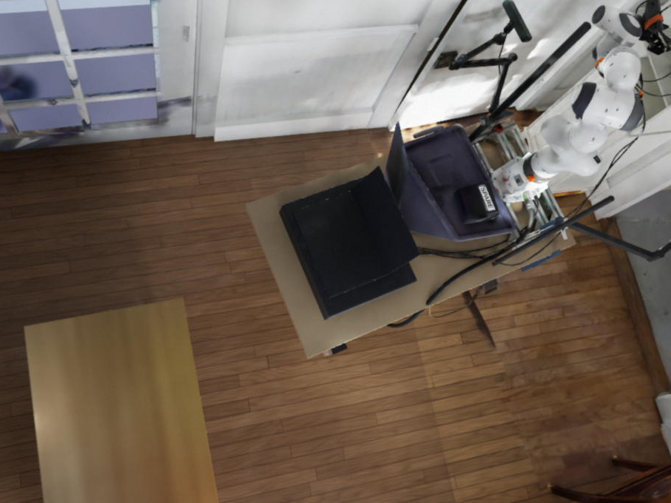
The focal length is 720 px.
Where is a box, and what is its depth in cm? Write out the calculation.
Pixel: (473, 201)
Edge pixels: (458, 208), (494, 197)
Size in the image = sqrt((494 - 458)^2 + (208 - 197)^2) = 38 px
Actual size ≈ 13.7 cm
Depth = focal length * actual size / size in the image = 720 * 13.7 / 38 = 259.6 cm
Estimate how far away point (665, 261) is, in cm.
385.9
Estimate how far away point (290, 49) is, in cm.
291.5
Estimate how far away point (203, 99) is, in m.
3.16
